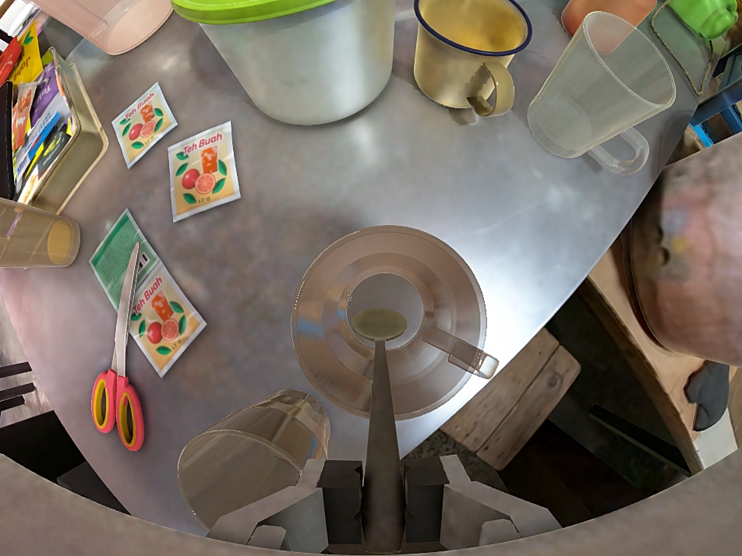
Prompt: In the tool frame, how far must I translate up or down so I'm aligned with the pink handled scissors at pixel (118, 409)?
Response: 5.7 cm down

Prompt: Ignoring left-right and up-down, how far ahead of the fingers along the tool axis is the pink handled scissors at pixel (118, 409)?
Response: 15.4 cm

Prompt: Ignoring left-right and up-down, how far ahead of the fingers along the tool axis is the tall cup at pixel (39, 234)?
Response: 10.1 cm

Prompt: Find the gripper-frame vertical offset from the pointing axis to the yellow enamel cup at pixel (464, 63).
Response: 20.6 cm up

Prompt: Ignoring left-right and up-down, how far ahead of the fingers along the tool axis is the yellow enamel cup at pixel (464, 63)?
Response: 9.3 cm

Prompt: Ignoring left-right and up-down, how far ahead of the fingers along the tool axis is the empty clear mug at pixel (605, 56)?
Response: 8.0 cm

